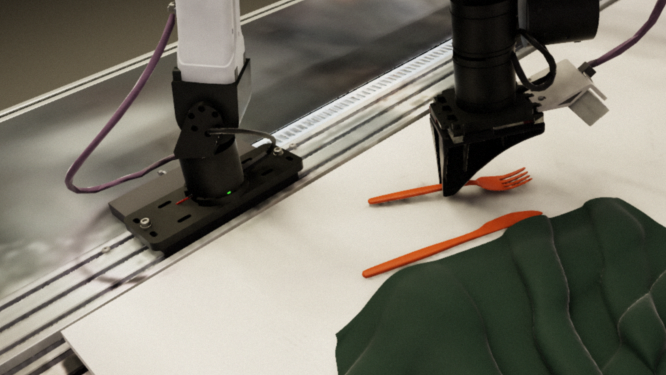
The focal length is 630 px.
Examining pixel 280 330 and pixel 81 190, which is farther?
pixel 81 190

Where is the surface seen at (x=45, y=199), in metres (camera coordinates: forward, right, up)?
(0.770, -0.347, -0.015)

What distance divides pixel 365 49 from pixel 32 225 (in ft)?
1.881

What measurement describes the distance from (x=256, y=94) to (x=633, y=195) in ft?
1.769

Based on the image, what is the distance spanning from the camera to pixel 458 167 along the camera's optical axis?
25.39 inches

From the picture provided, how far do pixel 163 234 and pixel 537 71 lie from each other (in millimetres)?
570

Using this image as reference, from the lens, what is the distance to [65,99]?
1020 millimetres

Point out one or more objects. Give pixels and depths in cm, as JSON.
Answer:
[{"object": "orange fork", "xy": [480, 182], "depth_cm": 67.4}]

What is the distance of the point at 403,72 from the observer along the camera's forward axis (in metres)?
0.954

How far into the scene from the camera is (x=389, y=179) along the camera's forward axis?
2.340ft

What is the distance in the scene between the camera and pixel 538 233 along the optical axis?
1.938 feet

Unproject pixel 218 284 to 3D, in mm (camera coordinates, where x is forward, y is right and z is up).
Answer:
(599, -108, -91)

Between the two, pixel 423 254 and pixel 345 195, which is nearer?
pixel 423 254

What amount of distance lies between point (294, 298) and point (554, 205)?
0.917 ft

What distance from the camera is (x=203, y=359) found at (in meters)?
0.524

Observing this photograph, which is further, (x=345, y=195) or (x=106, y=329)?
(x=345, y=195)

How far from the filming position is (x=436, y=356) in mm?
481

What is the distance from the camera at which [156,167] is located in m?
0.762
